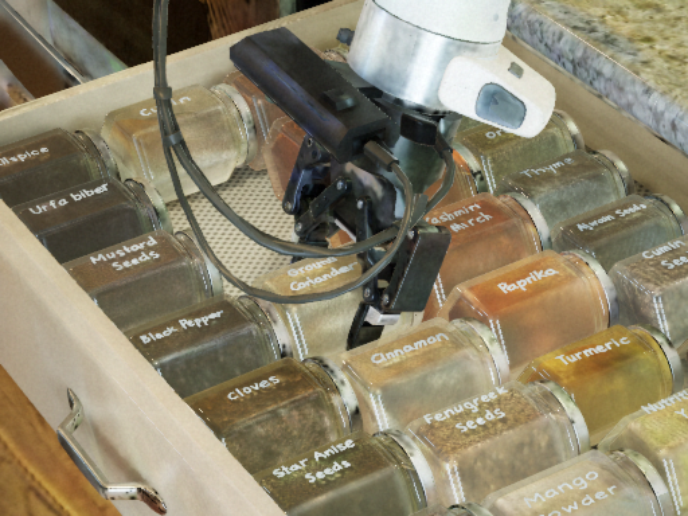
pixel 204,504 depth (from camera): 1.087 m.
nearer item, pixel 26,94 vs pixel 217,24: Pixel 217,24.
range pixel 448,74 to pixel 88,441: 0.319 m.
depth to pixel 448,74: 1.192 m.
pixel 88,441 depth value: 1.236 m.
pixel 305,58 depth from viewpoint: 1.199 m.
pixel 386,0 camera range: 1.192 m.
